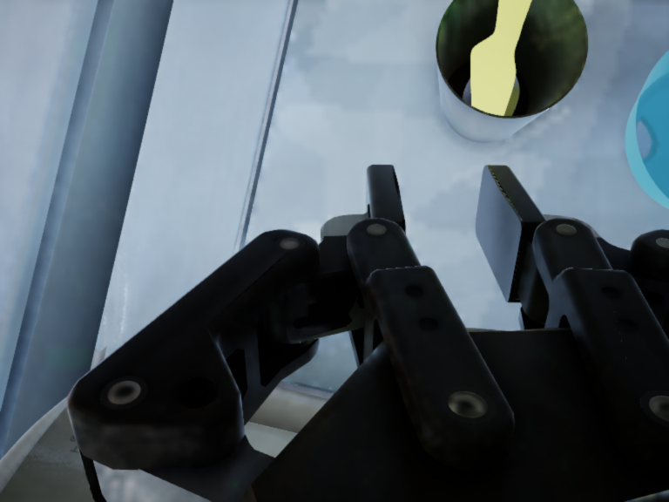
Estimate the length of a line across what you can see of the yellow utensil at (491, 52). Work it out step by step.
Actual size ≈ 2.3 cm
Edges: (473, 48), (513, 57)
Size in pixels = √((513 − 473)² + (57 − 48)²) = 41 px
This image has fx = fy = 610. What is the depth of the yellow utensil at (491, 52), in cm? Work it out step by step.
Depth = focal length × actual size / size in pixels = 610 × 2.3 / 41 = 34.2 cm
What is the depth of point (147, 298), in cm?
42.8
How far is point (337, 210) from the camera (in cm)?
41.9
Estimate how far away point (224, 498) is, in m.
0.080
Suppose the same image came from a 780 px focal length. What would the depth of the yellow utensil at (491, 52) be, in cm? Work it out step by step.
Depth = focal length × actual size / size in pixels = 780 × 2.3 / 41 = 43.8 cm
